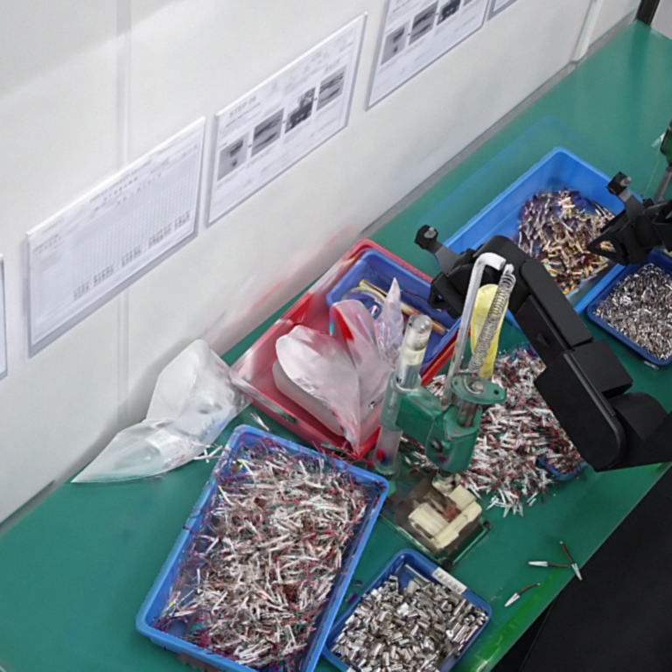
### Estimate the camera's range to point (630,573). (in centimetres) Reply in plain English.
The scene depth at point (630,573) is 271 centimeters.

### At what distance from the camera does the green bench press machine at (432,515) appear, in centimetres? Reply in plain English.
The depth of the green bench press machine at (432,515) is 208 centimeters.

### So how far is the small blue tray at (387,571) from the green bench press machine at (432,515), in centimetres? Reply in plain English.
The vector from the small blue tray at (387,571) to the green bench press machine at (432,515) has a length of 11 centimeters.

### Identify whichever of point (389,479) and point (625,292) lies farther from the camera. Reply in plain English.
Given point (389,479) and point (625,292), the farther one from the lens is point (625,292).

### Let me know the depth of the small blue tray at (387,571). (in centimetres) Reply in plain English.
From where the picture was taken, the small blue tray at (387,571) is about 204 centimeters away.

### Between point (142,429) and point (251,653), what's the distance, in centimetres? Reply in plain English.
The straight-line distance between point (142,429) and point (251,653) is 38 centimeters.

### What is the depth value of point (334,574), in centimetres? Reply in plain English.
The distance between the camera and point (334,574) comes out to 199 centimeters.

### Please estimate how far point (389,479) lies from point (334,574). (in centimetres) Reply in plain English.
From point (389,479) to point (334,574) it is 19 centimeters.

